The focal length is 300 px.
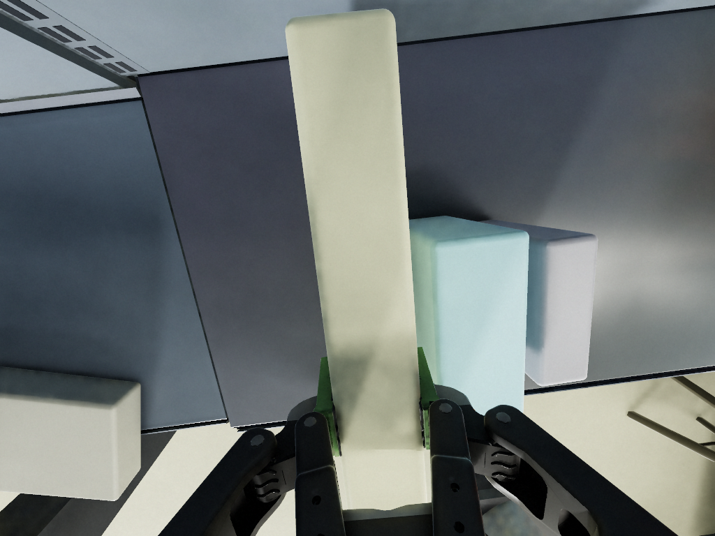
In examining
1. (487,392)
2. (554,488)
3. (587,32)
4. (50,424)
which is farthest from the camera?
(50,424)

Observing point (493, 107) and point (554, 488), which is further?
point (493, 107)

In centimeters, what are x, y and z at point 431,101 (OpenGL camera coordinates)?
(6.6, 14.8, -26.2)

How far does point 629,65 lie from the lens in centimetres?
26.1

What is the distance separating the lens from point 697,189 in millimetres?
290

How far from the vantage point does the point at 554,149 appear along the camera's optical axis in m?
0.28

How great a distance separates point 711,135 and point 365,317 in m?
0.40

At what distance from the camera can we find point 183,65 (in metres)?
0.25

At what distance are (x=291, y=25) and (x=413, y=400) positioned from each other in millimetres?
135

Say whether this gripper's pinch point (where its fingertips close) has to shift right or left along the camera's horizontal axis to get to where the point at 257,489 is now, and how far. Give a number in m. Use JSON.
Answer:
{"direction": "left", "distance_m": 0.043}

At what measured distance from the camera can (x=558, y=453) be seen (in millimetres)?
87

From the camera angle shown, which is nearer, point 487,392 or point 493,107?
point 487,392

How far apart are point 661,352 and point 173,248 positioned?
1.751ft

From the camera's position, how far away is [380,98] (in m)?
0.09

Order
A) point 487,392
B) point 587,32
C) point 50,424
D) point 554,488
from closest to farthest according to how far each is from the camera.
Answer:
point 554,488 → point 487,392 → point 587,32 → point 50,424

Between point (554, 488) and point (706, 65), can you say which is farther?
point (706, 65)

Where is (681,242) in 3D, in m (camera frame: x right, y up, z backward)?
(0.331, 0.026, -0.302)

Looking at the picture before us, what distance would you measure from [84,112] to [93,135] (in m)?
0.02

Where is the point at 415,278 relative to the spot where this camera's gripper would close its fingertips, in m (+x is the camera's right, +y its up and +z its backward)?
(0.033, 0.044, -0.055)

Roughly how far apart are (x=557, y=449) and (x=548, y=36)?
0.32m

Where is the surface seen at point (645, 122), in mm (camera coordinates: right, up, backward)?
(266, 134, -273)

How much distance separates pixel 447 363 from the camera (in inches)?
6.93

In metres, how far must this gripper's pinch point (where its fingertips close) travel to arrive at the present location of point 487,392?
0.08

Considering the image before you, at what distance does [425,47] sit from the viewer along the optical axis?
0.25 m

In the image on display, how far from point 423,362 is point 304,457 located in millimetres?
66

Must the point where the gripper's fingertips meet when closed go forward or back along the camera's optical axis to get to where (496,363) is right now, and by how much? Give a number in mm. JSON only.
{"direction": "forward", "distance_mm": 23}

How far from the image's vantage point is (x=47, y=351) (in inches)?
11.97
